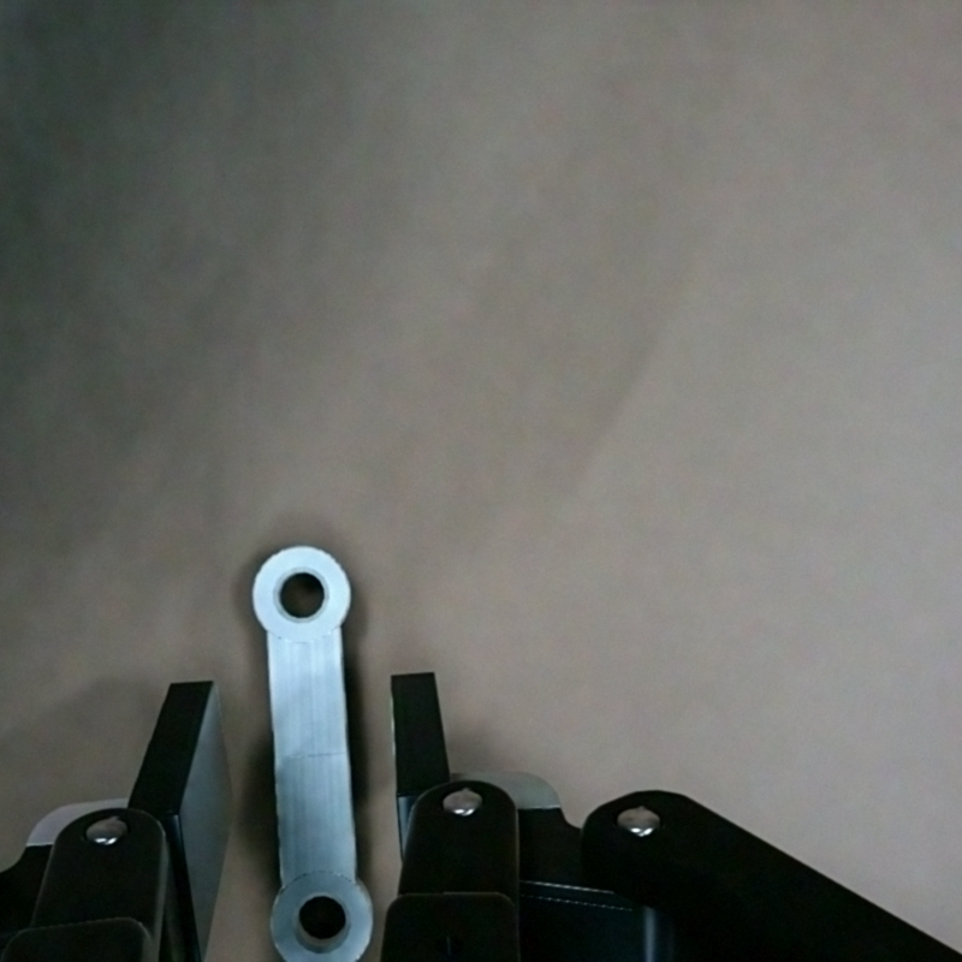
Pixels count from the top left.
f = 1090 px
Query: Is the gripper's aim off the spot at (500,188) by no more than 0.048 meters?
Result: No
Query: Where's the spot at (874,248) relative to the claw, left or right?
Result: Right
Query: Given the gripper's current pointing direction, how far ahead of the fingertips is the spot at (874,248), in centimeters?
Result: 4.2 centimeters
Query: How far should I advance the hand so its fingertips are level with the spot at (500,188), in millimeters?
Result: 48 millimeters
